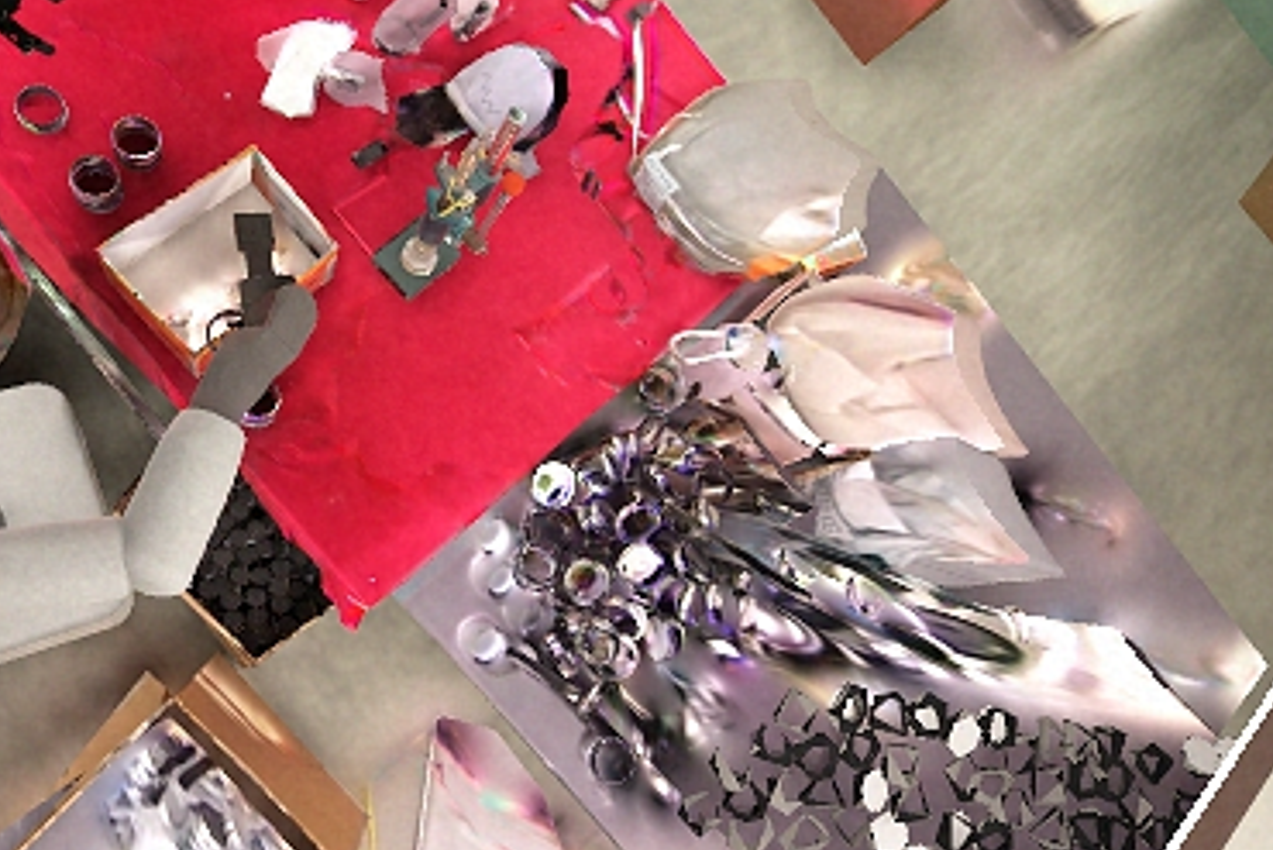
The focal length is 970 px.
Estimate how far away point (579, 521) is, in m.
1.59
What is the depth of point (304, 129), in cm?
163.5
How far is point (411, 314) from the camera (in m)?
1.62
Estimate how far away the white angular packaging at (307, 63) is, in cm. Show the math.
Real span ≈ 17.1 cm
Opposite edges: (307, 21), (307, 117)
Apparent span = 117 − 21 = 96 px
Depth = focal length × real span / apparent span = 970 × 17.1 / 96 = 172.8 cm
